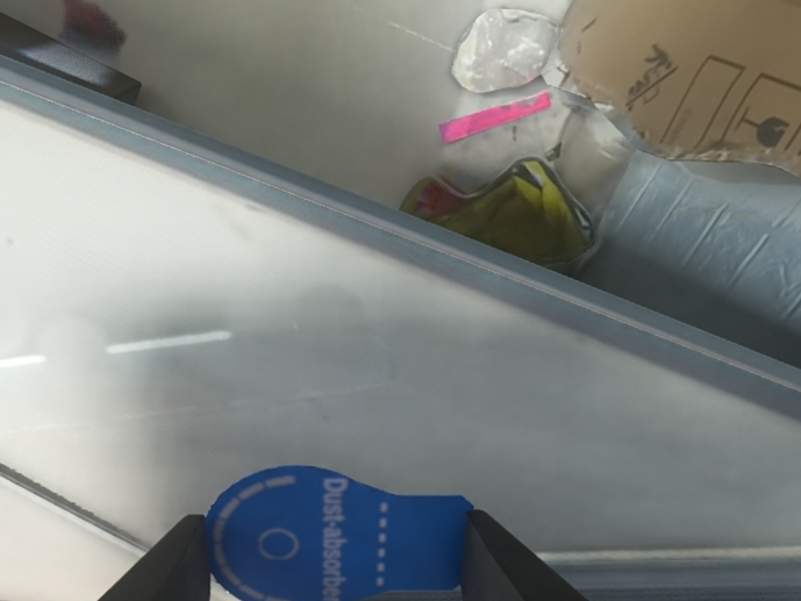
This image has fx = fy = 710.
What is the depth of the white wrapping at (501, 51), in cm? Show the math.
Actual span ≈ 10.6 cm
Edges: (464, 34), (541, 69)
Span in pixels = √((541 − 464)² + (69 − 34)²) = 85 px
Distance from the camera = focal length × actual span / span in pixels = 710 × 10.6 / 85 = 88.5 cm
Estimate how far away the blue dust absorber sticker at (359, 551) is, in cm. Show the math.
Actual span ≈ 4.1 cm
Edges: (204, 522), (461, 570)
Span in pixels = √((461 − 204)² + (570 − 522)²) = 261 px
Distance from the camera = focal length × actual span / span in pixels = 710 × 4.1 / 261 = 11.2 cm
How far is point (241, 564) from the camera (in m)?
0.113
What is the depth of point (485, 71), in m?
0.873
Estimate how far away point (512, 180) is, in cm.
88.3
